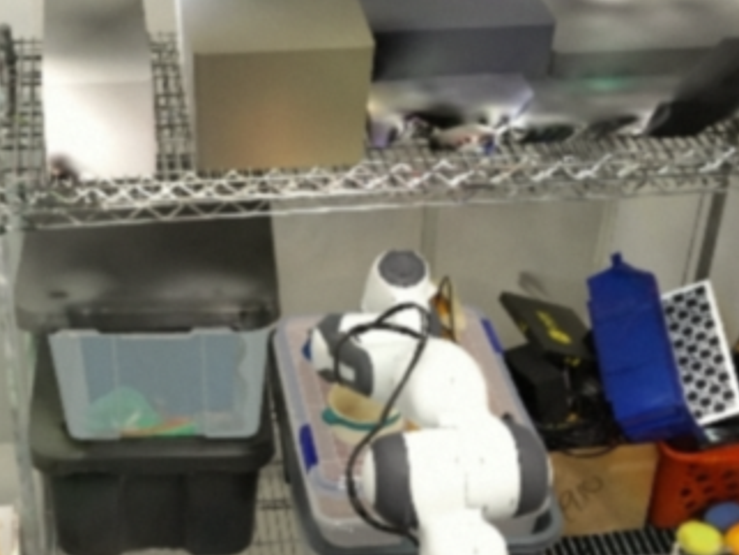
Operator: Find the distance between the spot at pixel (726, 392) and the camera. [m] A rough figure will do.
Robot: 2.6 m
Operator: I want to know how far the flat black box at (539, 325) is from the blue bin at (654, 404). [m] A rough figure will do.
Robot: 0.3 m
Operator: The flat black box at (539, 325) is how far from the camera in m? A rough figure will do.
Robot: 2.9 m
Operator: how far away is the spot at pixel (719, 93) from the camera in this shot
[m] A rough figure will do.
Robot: 2.2 m
